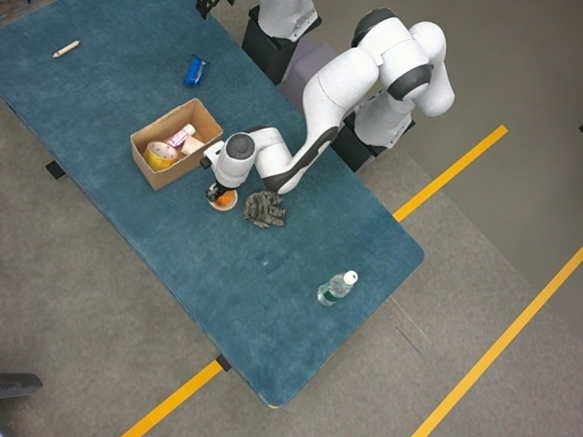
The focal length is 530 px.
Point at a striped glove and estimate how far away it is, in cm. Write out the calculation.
Position in the image: (257, 206)
Edges: (245, 203), (287, 216)
Apparent size = √((287 − 245)² + (216 − 203)²) = 44 px
Actual size ≈ 13.9 cm
Depth = focal length × actual size ÷ apparent size = 530 × 13.9 ÷ 44 = 167.4 cm
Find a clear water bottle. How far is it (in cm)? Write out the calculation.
Position in the image: (327, 292)
Edges: (328, 280), (340, 298)
Apparent size = √((340 − 328)² + (298 − 280)²) = 22 px
Actual size ≈ 6.1 cm
Depth = focal length × actual size ÷ apparent size = 530 × 6.1 ÷ 22 = 147.0 cm
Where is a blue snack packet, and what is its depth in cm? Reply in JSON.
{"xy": [196, 73], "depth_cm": 167.9}
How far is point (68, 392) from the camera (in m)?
2.029
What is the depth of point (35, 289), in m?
2.108
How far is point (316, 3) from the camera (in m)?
2.883
